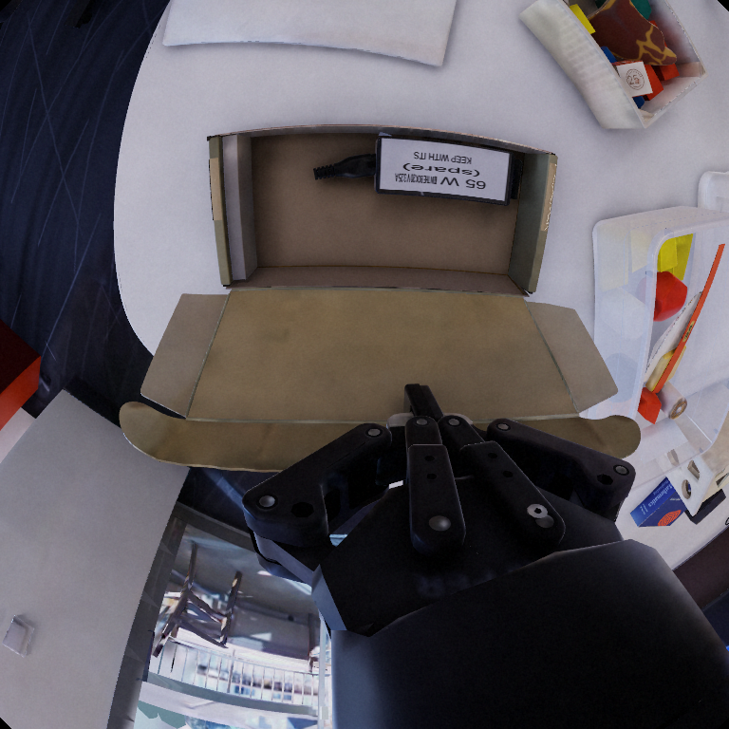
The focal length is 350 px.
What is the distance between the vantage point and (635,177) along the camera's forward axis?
0.243m

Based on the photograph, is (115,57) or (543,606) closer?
(543,606)

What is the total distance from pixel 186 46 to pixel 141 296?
248 mm

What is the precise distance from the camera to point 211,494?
5.440 ft

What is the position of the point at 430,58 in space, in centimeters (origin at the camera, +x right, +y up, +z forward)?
(5.1, 23.8, 19.5)

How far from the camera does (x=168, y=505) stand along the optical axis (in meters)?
1.185

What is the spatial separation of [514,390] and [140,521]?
1398 mm

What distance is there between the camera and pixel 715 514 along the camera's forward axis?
0.745 meters

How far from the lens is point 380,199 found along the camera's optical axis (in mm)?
266

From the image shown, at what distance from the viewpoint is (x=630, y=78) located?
0.488 ft

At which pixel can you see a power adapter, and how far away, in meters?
(500, 185), 0.233 meters

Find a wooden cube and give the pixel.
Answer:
[636, 76]

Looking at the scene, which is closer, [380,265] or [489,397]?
[489,397]

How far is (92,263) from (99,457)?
76.1cm

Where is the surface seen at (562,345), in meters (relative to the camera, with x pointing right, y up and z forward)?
(0.147, 0.014, 0.232)

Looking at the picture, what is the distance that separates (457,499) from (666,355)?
42.5cm

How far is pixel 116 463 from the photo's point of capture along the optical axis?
1.138 m

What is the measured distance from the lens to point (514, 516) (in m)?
0.075

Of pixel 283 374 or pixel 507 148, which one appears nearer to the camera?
pixel 283 374
